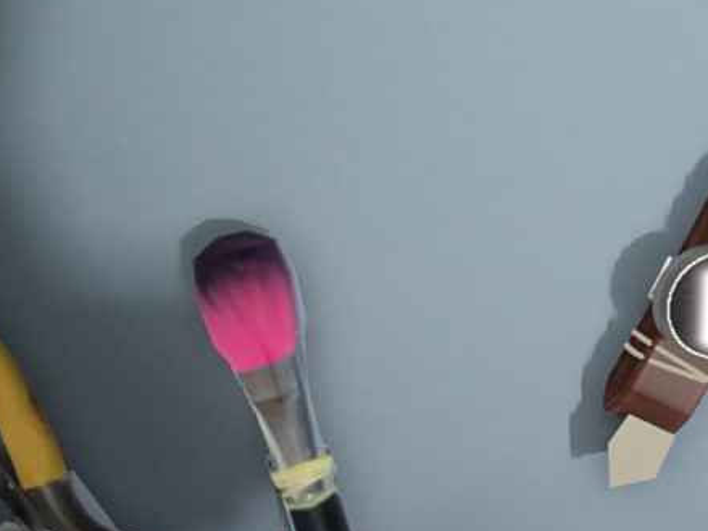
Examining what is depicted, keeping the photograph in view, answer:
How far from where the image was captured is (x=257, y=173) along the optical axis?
6.13 inches

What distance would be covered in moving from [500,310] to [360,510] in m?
0.068

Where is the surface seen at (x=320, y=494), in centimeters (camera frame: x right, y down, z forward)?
(-0.8, 5.7, 14.8)

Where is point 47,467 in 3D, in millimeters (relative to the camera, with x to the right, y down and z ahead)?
(-77, 53, 165)

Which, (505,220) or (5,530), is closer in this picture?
(505,220)

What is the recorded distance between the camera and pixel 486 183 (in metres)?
0.147

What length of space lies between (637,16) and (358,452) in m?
0.130

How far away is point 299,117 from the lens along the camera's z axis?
15.2 centimetres

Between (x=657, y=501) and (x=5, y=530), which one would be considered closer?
(x=657, y=501)

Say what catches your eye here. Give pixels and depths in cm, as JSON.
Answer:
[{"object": "brown strap watch", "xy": [665, 370], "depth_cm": 13.2}, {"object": "black handled brush", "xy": [266, 326], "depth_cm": 13.9}]

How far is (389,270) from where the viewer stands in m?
0.153

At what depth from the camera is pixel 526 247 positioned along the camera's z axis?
148 millimetres

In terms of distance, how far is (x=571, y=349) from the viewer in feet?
0.488

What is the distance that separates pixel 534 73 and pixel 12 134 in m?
0.127

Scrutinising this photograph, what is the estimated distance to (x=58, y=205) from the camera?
16.4cm

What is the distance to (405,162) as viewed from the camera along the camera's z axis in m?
0.150

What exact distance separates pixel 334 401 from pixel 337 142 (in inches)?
2.61
